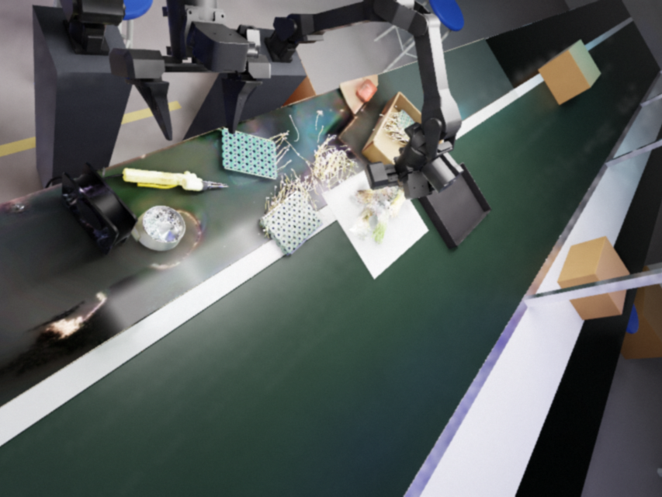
**Question:** How far away does the silvery-white can at (154, 225) sit from the point where this was shot? Roughly is fine.
**Answer:** The silvery-white can at (154, 225) is at a depth of 68 cm.

**Question:** What's the z-distance of the green board at (242, 145) from the camera? Roughly is fine.
**Answer:** The camera's distance to the green board at (242, 145) comes out to 86 cm.

**Question:** camera to the black fan at (98, 205) distance pls
Roughly is fine.
**Answer:** From the viewpoint of this photo, the black fan at (98, 205) is 56 cm away.

**Question:** I want to know how far the black fan at (98, 205) is from the green board at (242, 145). Roughly is fine.
**Answer:** Going straight from the black fan at (98, 205) to the green board at (242, 145) covers 37 cm.

**Question:** What distance separates the surface at (476, 370) from the camera? Roughly is fine.
**Answer:** The surface at (476, 370) appears at a camera distance of 112 cm.

**Question:** Who is nearer to the camera, the surface at (451, 215) or the surface at (399, 432)?
**Answer:** The nearer to the camera, of the surface at (451, 215) and the surface at (399, 432), is the surface at (399, 432).

